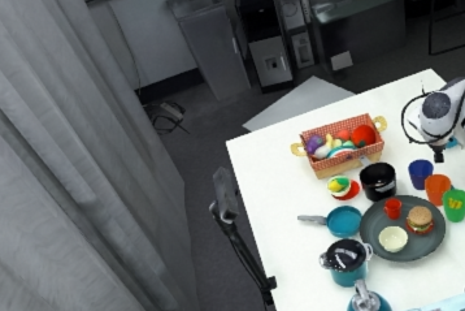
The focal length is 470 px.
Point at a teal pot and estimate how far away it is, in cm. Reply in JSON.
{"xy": [361, 275], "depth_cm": 128.9}
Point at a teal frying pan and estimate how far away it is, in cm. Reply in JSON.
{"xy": [339, 228], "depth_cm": 146.3}
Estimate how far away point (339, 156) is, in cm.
155.7
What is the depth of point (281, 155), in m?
1.768
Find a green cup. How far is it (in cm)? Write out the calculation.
Location: (456, 195)
Endpoints: (455, 188), (455, 222)
Size in pixels = 222 − 188 = 34 px
Physical size ≈ 9.9 cm
Distance = focal length × physical size ÷ size in pixels = 470 × 9.9 ÷ 34 = 136.9 cm
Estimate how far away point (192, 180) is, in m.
2.994
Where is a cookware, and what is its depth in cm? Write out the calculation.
Location: (352, 258)
Endpoints: (326, 255), (365, 255)
Size in pixels = 365 − 326 = 39 px
Physical size ≈ 11.0 cm
Distance = focal length × physical size ÷ size in pixels = 470 × 11.0 ÷ 39 = 132.6 cm
